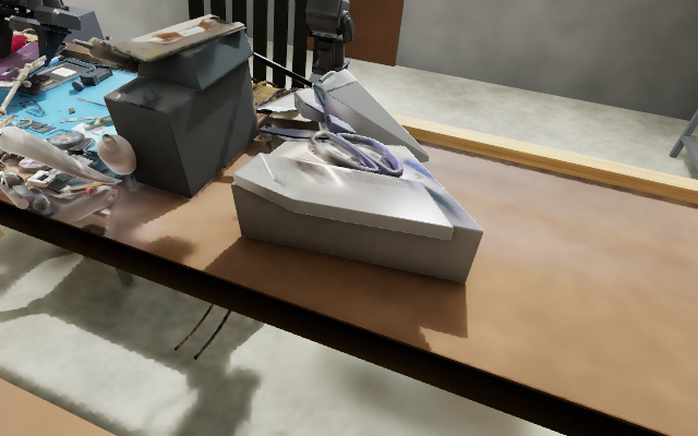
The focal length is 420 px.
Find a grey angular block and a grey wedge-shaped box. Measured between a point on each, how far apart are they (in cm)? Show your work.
Grey angular block: at (261, 176), depth ≈ 43.9 cm
Grey wedge-shaped box: at (345, 105), depth ≈ 57.1 cm
Offset across the image ≈ 14.1 cm
Depth offset = 57.1 - 43.9 = 13.2 cm
Straight-line distance = sqrt(offset across the image^2 + depth offset^2) = sqrt(14.1^2 + 13.2^2) = 19.3 cm
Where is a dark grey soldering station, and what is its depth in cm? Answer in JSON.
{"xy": [203, 123], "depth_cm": 55.7}
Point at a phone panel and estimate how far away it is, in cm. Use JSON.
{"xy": [152, 45], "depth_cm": 52.3}
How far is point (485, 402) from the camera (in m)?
0.41
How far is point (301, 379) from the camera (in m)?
1.17
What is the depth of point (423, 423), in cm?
109.7
